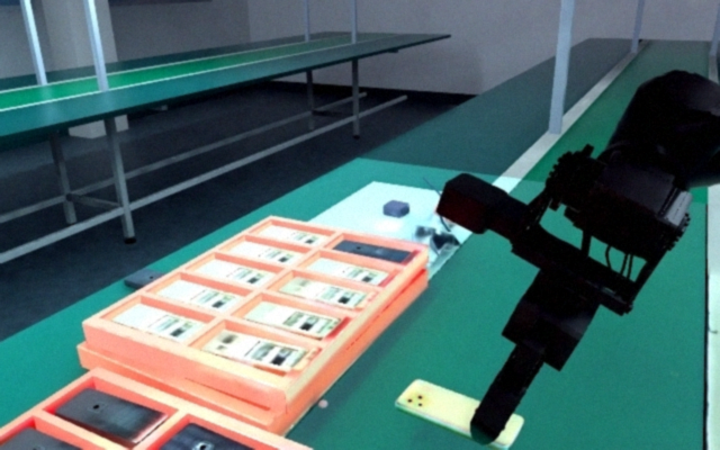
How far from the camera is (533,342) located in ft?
1.566

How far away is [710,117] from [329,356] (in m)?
0.445

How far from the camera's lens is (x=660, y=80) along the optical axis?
0.476m

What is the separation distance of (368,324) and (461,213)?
1.041ft

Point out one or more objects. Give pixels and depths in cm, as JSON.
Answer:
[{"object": "orange compartment tray", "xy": [237, 379], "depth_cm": 63.6}, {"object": "cream phone back cover", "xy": [432, 402], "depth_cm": 61.3}]

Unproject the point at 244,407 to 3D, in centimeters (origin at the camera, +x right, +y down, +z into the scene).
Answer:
(-12.1, 19.2, 63.1)

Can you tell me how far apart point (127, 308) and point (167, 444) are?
0.250m

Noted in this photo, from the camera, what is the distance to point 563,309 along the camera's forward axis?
0.477 metres

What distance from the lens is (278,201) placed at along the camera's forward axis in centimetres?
131.9

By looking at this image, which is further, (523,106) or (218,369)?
(523,106)

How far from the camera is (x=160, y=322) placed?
748 mm

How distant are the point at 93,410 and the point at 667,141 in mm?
607

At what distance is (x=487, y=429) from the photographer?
0.520 m

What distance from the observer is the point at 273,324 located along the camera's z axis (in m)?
0.734

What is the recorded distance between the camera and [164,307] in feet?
2.567

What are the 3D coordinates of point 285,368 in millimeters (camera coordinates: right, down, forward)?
(-81, 155, 650)

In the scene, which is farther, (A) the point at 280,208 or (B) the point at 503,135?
(B) the point at 503,135

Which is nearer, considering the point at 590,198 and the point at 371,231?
the point at 590,198
